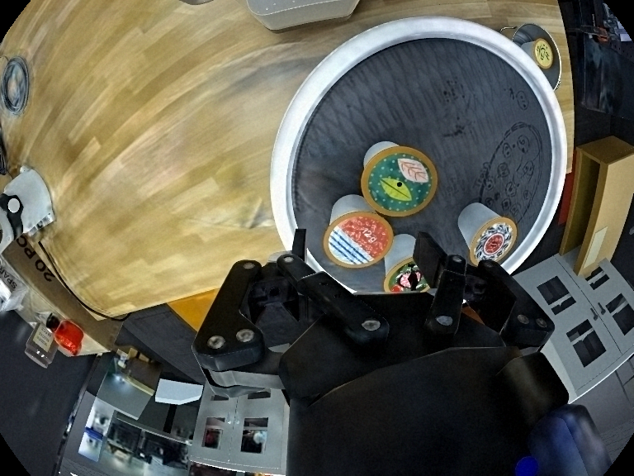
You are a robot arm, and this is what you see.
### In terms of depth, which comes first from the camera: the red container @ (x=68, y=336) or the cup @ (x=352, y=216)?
cup

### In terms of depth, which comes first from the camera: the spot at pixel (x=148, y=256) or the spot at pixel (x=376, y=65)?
spot at pixel (x=376, y=65)

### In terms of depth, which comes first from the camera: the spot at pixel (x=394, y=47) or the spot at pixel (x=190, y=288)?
spot at pixel (x=394, y=47)

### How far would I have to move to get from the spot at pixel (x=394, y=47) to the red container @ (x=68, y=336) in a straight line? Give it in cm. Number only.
114.3

